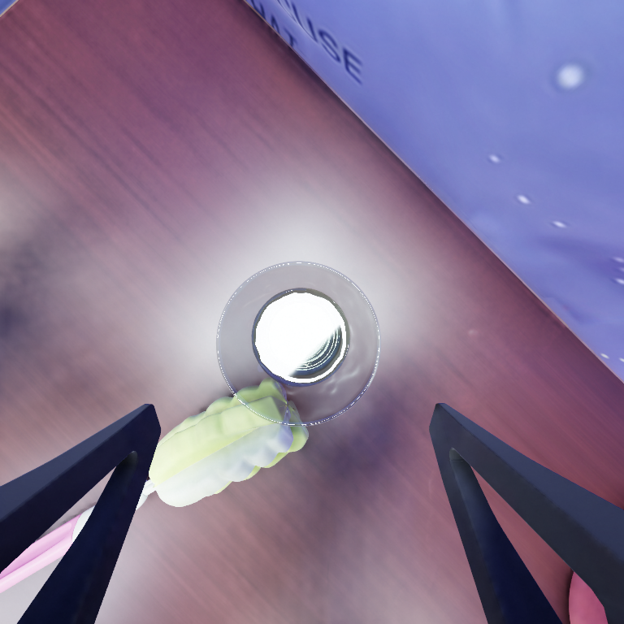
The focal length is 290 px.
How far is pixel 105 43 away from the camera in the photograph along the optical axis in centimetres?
23.6

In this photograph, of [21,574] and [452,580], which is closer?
[21,574]

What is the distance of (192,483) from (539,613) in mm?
169

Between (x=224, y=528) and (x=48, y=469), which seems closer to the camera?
(x=48, y=469)

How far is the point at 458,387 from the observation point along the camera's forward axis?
233 millimetres

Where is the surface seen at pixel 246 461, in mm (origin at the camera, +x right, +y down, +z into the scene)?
(-40, 91, 180)

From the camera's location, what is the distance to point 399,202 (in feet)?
0.78

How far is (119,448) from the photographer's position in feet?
0.27

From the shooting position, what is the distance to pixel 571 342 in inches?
9.29

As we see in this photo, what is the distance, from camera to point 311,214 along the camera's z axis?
0.23 meters

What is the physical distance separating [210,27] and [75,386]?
0.30 metres

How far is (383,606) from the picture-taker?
22.8 centimetres

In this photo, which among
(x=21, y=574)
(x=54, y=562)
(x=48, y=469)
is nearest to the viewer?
(x=48, y=469)

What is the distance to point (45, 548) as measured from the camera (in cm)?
20.4

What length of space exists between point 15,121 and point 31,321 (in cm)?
15.9

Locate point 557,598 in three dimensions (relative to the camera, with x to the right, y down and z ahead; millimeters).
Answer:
(192, 224, 230)
